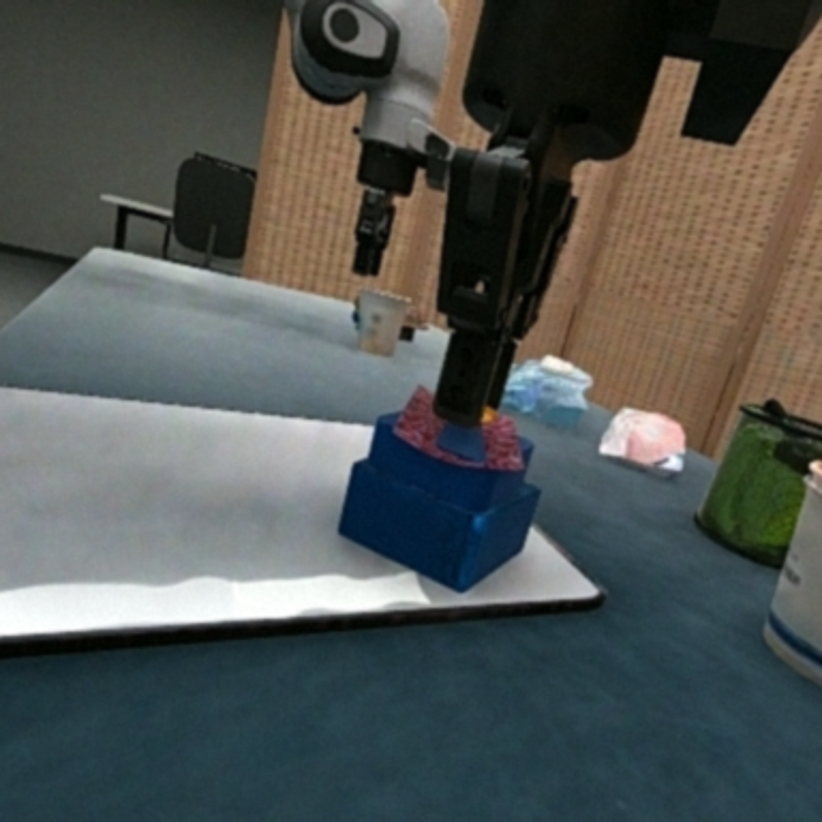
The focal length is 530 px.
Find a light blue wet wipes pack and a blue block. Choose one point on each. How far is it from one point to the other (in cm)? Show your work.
Light blue wet wipes pack: at (555, 394), depth ≈ 60.3 cm
Blue block: at (442, 499), depth ≈ 22.8 cm
Offset in the image plane ≈ 12.2 cm
Depth offset = 60.3 - 22.8 = 37.5 cm
Distance = sqrt(offset in the image plane^2 + depth offset^2) = sqrt(12.2^2 + 37.5^2) = 39.4 cm
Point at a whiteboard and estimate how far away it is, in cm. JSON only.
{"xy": [257, 527], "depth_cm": 23.9}
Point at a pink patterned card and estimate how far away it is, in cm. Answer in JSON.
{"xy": [422, 420], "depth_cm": 24.7}
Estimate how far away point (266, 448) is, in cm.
32.5
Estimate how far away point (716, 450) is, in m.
1.032
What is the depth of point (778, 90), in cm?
101.1
